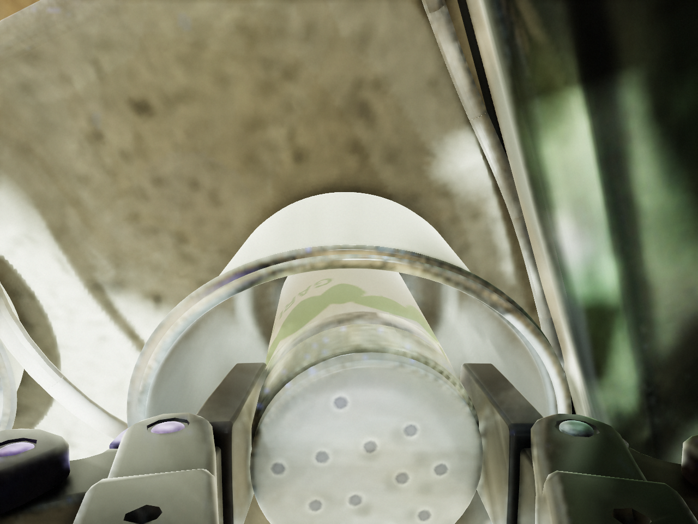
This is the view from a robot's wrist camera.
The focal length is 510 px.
Camera distance of point (x=117, y=90)? Measure in m. Leave out the unit.
0.163
Which one is farther, camera-wise: point (x=536, y=98) or point (x=655, y=392)?
point (x=655, y=392)
Nearer to camera: point (x=319, y=519), or point (x=1, y=131)?
point (x=319, y=519)
In three-dimensional space, how far apart are point (x=554, y=166) and point (x=319, y=519)? Measure in m. Leave out the unit.
0.099
Can you tell me whether point (x=433, y=492) or point (x=554, y=166) is closer to the camera?
point (x=433, y=492)
